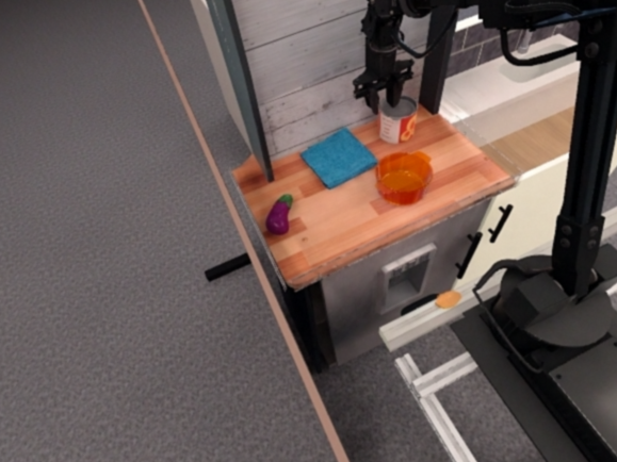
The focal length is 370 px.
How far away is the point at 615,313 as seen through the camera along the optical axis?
1.460ft

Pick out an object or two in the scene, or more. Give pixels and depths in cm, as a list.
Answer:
- orange container [402,174]: 61.8 cm
- blue folded cloth [350,153]: 65.1 cm
- purple eggplant [280,223]: 56.0 cm

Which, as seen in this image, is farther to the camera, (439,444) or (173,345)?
(173,345)

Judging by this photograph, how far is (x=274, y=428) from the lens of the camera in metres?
0.961

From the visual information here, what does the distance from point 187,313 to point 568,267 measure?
3.548ft

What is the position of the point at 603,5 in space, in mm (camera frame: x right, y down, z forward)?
(181, -138, 225)

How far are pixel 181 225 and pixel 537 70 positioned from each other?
1.198m

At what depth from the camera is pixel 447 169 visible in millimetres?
615

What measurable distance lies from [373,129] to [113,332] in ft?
3.365

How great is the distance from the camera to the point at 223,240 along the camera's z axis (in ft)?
4.387

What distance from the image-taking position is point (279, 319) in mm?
241

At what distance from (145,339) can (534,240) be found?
120.7cm

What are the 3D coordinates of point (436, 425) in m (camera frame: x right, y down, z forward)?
(0.147, 0.223, 0.419)

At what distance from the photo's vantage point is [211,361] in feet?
3.556

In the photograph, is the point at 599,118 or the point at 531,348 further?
the point at 531,348

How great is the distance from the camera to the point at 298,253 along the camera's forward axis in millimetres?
553

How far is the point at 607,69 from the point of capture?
0.240 m

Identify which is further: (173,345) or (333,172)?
(173,345)
